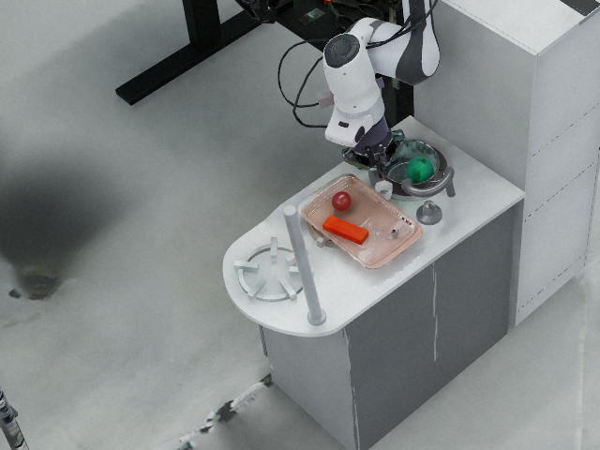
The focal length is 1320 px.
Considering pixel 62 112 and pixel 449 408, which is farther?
pixel 62 112

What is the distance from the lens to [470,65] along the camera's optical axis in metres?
2.512

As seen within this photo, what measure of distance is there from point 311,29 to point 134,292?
873 mm

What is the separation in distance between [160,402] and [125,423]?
0.091 metres

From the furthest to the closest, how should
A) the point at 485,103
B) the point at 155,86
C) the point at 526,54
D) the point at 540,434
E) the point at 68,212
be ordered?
the point at 155,86 > the point at 68,212 > the point at 540,434 > the point at 485,103 > the point at 526,54

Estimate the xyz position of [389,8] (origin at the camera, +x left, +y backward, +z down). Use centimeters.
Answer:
(-17.8, -264.0, -43.1)

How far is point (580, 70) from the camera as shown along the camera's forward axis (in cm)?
250.2

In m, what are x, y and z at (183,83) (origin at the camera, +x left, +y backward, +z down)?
(0.320, -3.635, -0.387)

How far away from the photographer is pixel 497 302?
9.388 feet

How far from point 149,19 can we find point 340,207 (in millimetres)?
1470

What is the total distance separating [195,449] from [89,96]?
1193 millimetres

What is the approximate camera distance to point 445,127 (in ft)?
8.862

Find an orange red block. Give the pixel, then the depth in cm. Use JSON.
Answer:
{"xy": [347, 228], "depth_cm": 254.7}

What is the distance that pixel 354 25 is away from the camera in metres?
2.482

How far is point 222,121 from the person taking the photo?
3.524m

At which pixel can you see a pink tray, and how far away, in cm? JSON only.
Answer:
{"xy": [374, 209], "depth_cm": 259.3}

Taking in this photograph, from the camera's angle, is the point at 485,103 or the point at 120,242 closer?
the point at 485,103

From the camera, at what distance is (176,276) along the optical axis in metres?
3.188

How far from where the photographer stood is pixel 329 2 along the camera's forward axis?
2668 millimetres
